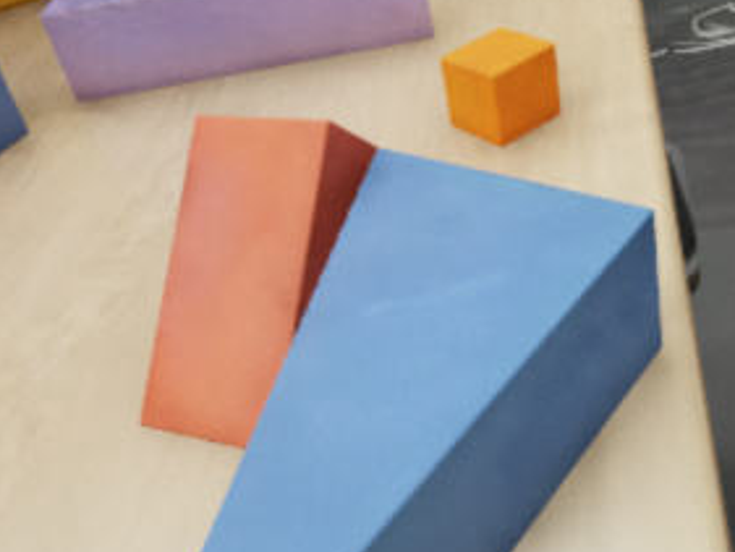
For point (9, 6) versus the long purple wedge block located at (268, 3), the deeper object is point (9, 6).
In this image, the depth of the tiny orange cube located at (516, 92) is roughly 29 centimetres.
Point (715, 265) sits 177 centimetres from the camera.
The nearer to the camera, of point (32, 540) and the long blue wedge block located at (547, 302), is the long blue wedge block located at (547, 302).
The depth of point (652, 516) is 18 centimetres.
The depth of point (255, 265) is 22 centimetres.
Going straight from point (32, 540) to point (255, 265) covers 7 centimetres.
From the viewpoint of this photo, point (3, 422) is 24 centimetres away.
